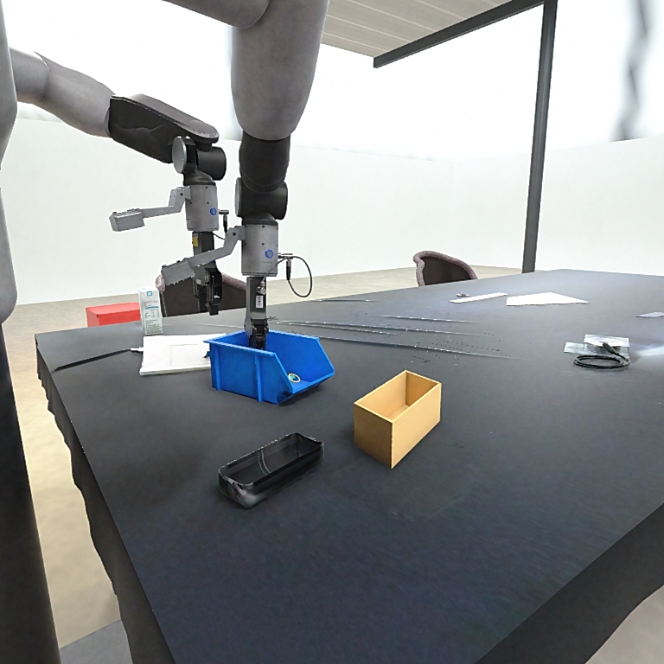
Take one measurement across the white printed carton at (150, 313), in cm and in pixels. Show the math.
True size ≈ 11.3 cm
Edges: (148, 287), (152, 334)
Apparent size = sqrt((152 - 148)^2 + (334 - 287)^2) = 47 px
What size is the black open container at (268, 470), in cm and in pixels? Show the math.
True size ≈ 11.5 cm
Edges: (223, 493), (323, 443)
Apparent size = sqrt((323 - 223)^2 + (493 - 443)^2) = 112 px
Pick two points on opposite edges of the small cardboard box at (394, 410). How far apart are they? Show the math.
True size ≈ 7.9 cm
Edges: (374, 390), (421, 438)
Apparent size = sqrt((421 - 374)^2 + (438 - 390)^2) = 67 px
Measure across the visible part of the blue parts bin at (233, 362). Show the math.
True size ≈ 18.5 cm
Edges: (210, 376), (325, 354)
Apparent size = sqrt((325 - 210)^2 + (376 - 354)^2) = 117 px
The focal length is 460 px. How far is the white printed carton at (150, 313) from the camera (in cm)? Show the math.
Depth = focal length * true size / apparent size = 460 * 11.3 / 47 = 110.6 cm
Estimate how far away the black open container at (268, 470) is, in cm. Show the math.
Depth = focal length * true size / apparent size = 460 * 11.5 / 112 = 47.2 cm
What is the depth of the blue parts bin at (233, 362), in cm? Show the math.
Depth = focal length * true size / apparent size = 460 * 18.5 / 117 = 72.7 cm
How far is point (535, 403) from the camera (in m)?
0.66
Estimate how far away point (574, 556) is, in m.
0.36
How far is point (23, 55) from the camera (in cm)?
73.9
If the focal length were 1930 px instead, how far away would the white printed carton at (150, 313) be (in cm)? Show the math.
Depth = focal length * true size / apparent size = 1930 * 11.3 / 47 = 464.0 cm
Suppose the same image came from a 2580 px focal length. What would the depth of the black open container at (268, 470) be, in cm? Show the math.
Depth = focal length * true size / apparent size = 2580 * 11.5 / 112 = 264.9 cm
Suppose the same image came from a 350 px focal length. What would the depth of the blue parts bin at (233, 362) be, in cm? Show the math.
Depth = focal length * true size / apparent size = 350 * 18.5 / 117 = 55.3 cm
